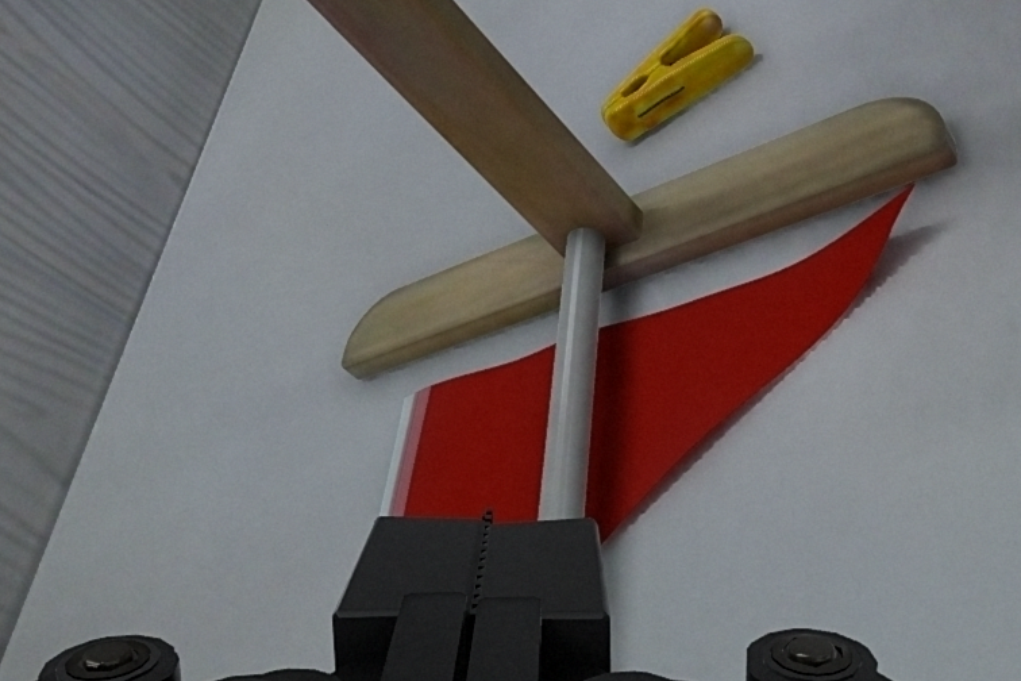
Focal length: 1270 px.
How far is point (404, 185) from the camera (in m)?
0.528
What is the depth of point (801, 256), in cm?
36.7
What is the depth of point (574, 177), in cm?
37.9
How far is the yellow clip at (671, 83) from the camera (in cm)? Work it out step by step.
True size ≈ 5.0 cm
Edges: (615, 136), (724, 36)
Size in the image = √((724 - 615)² + (136 - 36)²) = 148 px
Distance from the camera = focal length · true size / size in the image = 1270 · 5.0 / 148 = 42.9 cm
